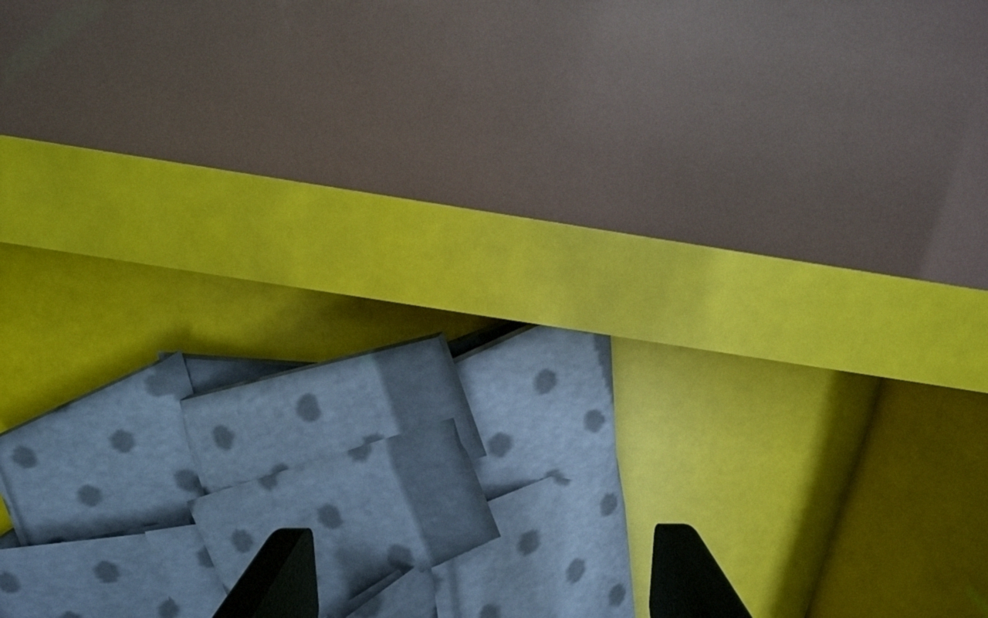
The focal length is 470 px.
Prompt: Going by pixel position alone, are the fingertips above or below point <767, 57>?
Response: Below

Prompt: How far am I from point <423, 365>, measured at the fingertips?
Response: Approx. 5.8 cm

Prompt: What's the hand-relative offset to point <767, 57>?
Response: Right: 9.2 cm; up: 11.6 cm; forward: 8.7 cm

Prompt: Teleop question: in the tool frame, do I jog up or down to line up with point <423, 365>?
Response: Up

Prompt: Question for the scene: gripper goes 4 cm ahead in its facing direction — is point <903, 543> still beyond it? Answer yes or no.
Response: Yes

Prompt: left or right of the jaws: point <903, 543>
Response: Right

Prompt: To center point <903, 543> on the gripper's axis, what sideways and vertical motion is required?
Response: Right: 13.6 cm; down: 4.0 cm

